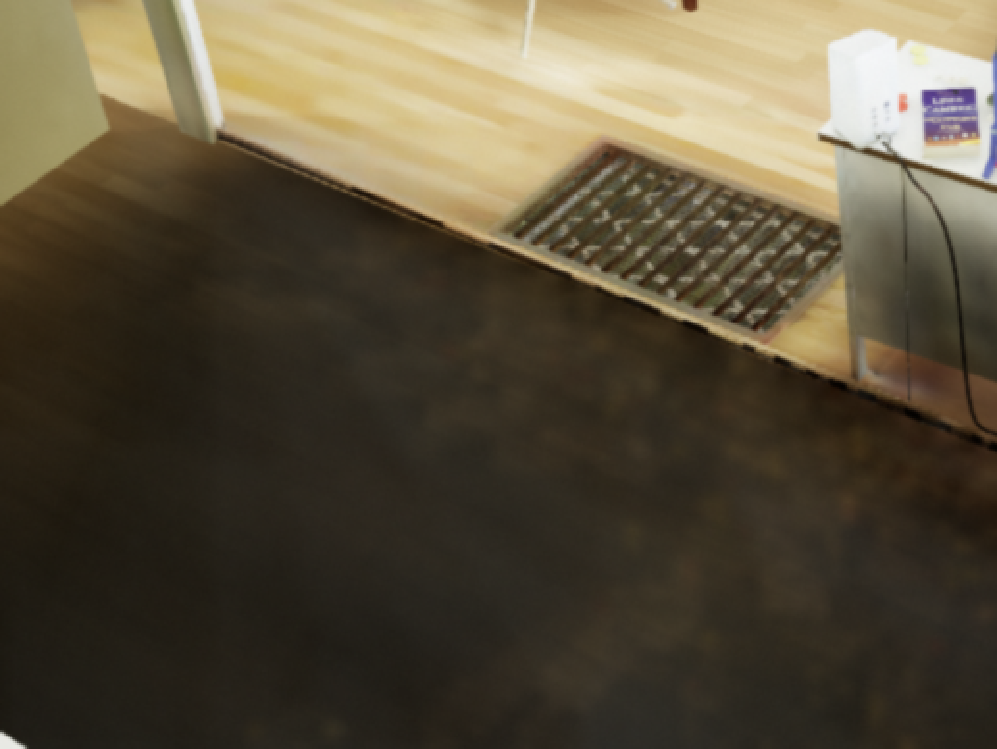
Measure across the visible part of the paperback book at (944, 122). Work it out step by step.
Real size ≈ 10.7 cm
Opposite edges: (920, 124), (977, 121)
Size in pixels = √((977 − 920)² + (124 − 121)²) = 57 px
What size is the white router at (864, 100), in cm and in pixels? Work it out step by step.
Real size ≈ 21.7 cm
Opposite edges: (861, 31), (866, 145)
Size in pixels = √((866 − 861)² + (145 − 31)²) = 114 px
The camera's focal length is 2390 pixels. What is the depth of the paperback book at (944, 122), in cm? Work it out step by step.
Depth = focal length × real size / size in pixels = 2390 × 10.7 / 57 = 448.6 cm
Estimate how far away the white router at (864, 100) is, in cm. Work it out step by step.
Depth = focal length × real size / size in pixels = 2390 × 21.7 / 114 = 454.9 cm
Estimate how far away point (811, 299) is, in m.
5.18
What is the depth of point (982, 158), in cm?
447.2
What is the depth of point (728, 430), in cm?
488.9
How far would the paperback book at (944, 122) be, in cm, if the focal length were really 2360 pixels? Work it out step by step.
Depth = focal length × real size / size in pixels = 2360 × 10.7 / 57 = 443.0 cm
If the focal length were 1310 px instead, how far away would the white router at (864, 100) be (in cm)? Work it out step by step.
Depth = focal length × real size / size in pixels = 1310 × 21.7 / 114 = 249.4 cm
